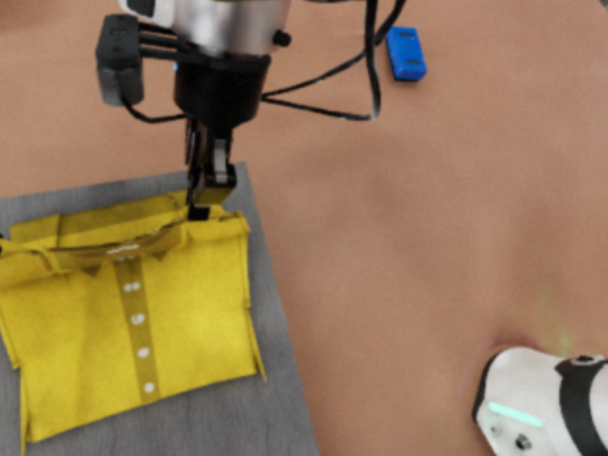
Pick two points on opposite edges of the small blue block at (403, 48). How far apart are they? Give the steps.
Physical span ≈ 11.4 cm
Edges: (399, 27), (411, 81)
Span in pixels = √((411 - 399)² + (81 - 27)²) = 55 px
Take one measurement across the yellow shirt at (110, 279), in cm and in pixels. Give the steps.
Physical span ≈ 23.3 cm
Edges: (88, 210), (150, 402)
Span in pixels = √((150 - 88)² + (402 - 210)²) = 202 px
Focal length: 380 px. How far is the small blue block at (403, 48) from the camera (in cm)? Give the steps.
Depth = focal length × physical span / span in pixels = 380 × 11.4 / 55 = 78.8 cm
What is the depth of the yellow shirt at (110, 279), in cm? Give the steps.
Depth = focal length × physical span / span in pixels = 380 × 23.3 / 202 = 43.8 cm
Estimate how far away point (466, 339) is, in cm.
58.6
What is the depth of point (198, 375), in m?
0.424
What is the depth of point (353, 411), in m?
0.526
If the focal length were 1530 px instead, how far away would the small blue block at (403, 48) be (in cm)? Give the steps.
Depth = focal length × physical span / span in pixels = 1530 × 11.4 / 55 = 317.1 cm
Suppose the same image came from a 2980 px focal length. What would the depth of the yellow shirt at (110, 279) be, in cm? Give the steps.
Depth = focal length × physical span / span in pixels = 2980 × 23.3 / 202 = 343.7 cm
